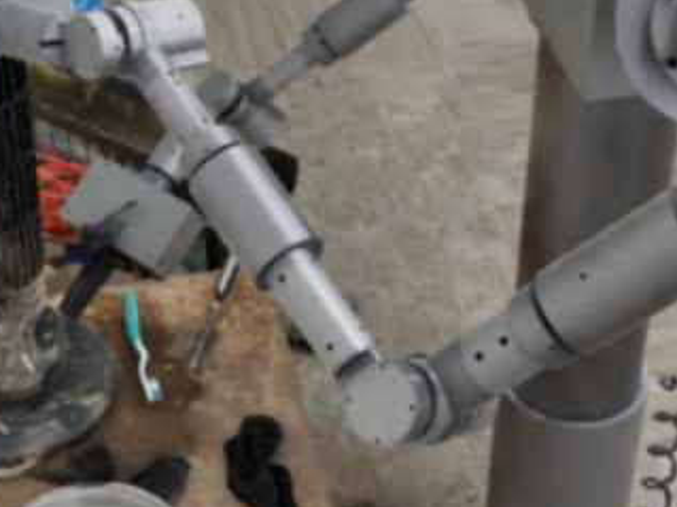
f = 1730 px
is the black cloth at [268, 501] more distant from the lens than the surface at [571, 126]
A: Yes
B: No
A

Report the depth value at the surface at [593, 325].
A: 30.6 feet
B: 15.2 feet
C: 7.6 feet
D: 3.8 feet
D

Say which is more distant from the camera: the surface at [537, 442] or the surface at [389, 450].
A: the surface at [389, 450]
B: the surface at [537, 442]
A

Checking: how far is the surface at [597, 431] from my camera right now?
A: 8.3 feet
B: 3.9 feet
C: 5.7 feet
C

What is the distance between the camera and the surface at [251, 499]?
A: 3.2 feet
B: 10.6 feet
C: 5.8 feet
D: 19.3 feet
C

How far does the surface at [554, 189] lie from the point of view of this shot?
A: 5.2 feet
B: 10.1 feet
A

